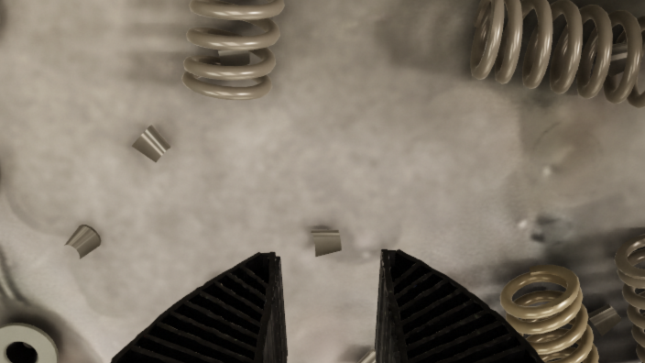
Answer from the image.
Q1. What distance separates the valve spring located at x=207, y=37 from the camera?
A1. 198 mm

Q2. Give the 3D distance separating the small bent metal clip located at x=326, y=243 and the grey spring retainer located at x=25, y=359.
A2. 118 mm

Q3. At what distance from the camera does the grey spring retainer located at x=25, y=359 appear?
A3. 266 mm

